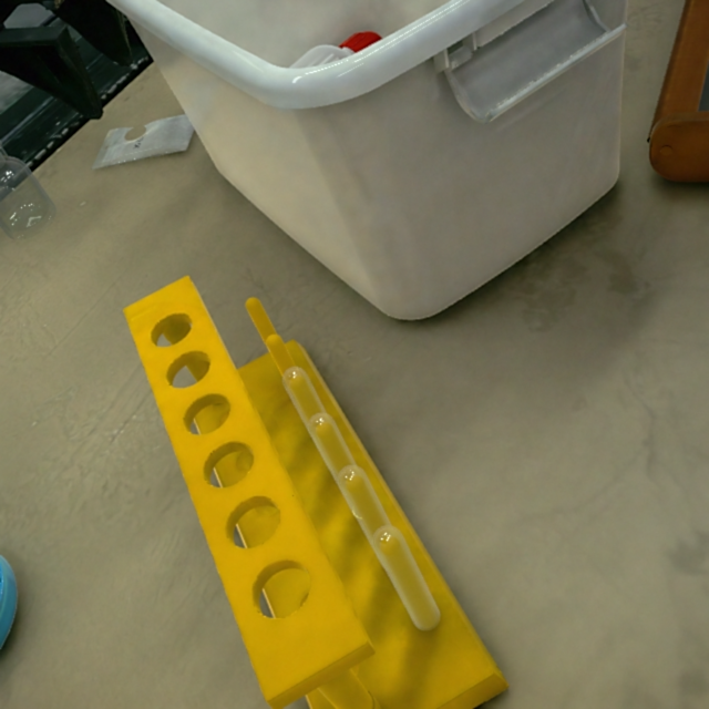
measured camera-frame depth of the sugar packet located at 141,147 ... 70.4cm
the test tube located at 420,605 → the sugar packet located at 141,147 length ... 52.0cm
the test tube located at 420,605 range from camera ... 32.4cm
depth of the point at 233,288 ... 55.0cm
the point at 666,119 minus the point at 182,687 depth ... 10.2cm
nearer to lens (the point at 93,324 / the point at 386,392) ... the point at 386,392
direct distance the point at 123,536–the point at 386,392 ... 16.4cm
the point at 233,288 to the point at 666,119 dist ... 29.4cm
